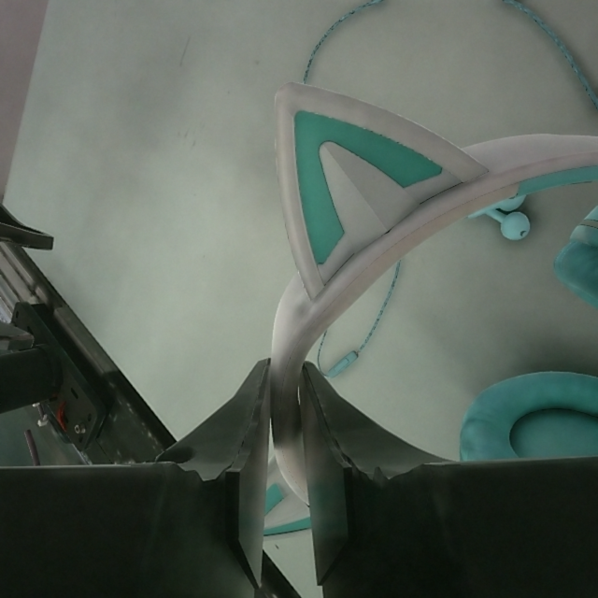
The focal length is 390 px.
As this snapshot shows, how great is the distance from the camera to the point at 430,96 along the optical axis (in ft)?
0.783

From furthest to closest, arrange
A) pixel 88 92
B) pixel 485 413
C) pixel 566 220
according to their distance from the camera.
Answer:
pixel 88 92 → pixel 566 220 → pixel 485 413

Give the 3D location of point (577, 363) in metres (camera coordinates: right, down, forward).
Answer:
(0.152, 0.035, 0.210)

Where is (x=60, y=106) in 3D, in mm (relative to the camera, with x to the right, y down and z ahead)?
(-276, -223, 446)

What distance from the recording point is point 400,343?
260 millimetres

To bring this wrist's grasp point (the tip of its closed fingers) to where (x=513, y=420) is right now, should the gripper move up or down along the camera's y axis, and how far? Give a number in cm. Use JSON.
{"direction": "down", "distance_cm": 3.6}

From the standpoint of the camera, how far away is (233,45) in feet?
1.026

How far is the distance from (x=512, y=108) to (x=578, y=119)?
3.3cm

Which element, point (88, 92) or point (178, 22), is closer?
point (178, 22)

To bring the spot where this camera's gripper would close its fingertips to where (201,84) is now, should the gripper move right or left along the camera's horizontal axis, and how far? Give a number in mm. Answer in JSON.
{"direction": "left", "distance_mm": 80}

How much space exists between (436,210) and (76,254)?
0.466 m

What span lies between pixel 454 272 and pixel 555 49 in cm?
12.8

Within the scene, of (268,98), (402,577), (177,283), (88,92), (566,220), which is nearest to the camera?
(402,577)

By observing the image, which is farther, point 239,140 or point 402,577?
point 239,140

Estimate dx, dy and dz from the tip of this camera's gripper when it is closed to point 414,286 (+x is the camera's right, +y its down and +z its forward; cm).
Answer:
(8.0, -3.0, 11.2)

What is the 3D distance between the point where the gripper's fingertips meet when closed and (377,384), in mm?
149

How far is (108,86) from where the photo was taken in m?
0.398

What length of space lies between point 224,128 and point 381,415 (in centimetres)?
26.1

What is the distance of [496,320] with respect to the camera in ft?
0.752

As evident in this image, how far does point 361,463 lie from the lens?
0.062 meters

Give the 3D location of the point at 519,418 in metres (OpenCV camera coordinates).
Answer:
(0.106, 0.058, 0.186)

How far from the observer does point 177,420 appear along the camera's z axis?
38.3 centimetres

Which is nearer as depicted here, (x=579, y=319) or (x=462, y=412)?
(x=579, y=319)

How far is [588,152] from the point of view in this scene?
0.090 meters

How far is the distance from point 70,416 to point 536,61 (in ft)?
1.709

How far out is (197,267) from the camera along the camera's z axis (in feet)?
1.156

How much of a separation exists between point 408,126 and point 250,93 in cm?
26.2
